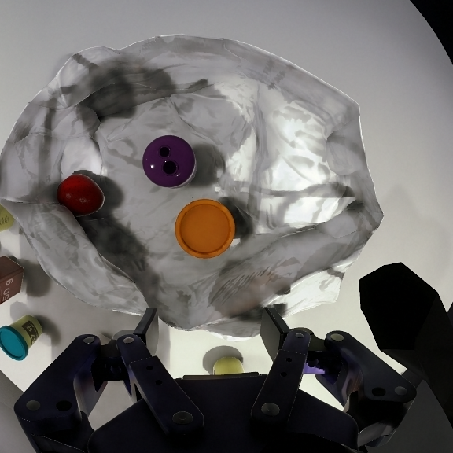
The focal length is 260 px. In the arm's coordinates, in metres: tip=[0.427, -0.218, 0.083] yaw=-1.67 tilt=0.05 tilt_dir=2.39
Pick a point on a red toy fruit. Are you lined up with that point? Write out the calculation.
Red toy fruit: pixel (78, 194)
Going straight down, the gripper lands at: (206, 274)
Offset right in the image ≈ -0.122 m
Offset up in the image ≈ 0.080 m
Image right, in the arm's axes = (cos(yaw), sin(yaw)) = (cos(-1.67), sin(-1.67)) = (-0.099, -0.995)
Image up, in the arm's axes = (-sin(yaw), cos(yaw)) = (0.995, -0.099)
Move = offset right × image right + offset up × image up = -0.122 × (-0.099, -0.995) + 0.080 × (0.995, -0.099) = (0.092, 0.113) m
Goal = tip + move = (0.427, -0.218) + (0.092, 0.113) = (0.519, -0.105) m
Length of the move = √(0.092² + 0.113²) = 0.146 m
Lined up (within 0.02 m)? 0.146 ≥ 0.02, so no
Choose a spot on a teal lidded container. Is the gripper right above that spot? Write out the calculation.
Teal lidded container: pixel (29, 333)
Going straight down, the gripper lands at: (206, 274)
Offset right in the image ≈ -0.228 m
Offset up in the image ≈ -0.094 m
Image right, in the arm's axes = (cos(yaw), sin(yaw)) = (cos(-1.67), sin(-1.67)) = (-0.099, -0.995)
Image up, in the arm's axes = (-sin(yaw), cos(yaw)) = (0.995, -0.099)
Move = offset right × image right + offset up × image up = -0.228 × (-0.099, -0.995) + (-0.094) × (0.995, -0.099) = (-0.071, 0.236) m
Goal = tip + move = (0.427, -0.218) + (-0.071, 0.236) = (0.356, 0.018) m
Length of the move = √((-0.071)² + 0.236²) = 0.246 m
Lined up (within 0.02 m)? 0.246 ≥ 0.02, so no
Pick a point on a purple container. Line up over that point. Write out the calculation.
Purple container: pixel (175, 165)
Going straight down, the gripper lands at: (206, 274)
Offset right in the image ≈ -0.026 m
Offset up in the image ≈ 0.102 m
Image right, in the arm's axes = (cos(yaw), sin(yaw)) = (cos(-1.67), sin(-1.67)) = (-0.099, -0.995)
Image up, in the arm's axes = (-sin(yaw), cos(yaw)) = (0.995, -0.099)
Move = offset right × image right + offset up × image up = -0.026 × (-0.099, -0.995) + 0.102 × (0.995, -0.099) = (0.104, 0.016) m
Goal = tip + move = (0.427, -0.218) + (0.104, 0.016) = (0.531, -0.202) m
Length of the move = √(0.104² + 0.016²) = 0.105 m
Lined up before the move (within 0.02 m)? 0.105 ≥ 0.02, so no
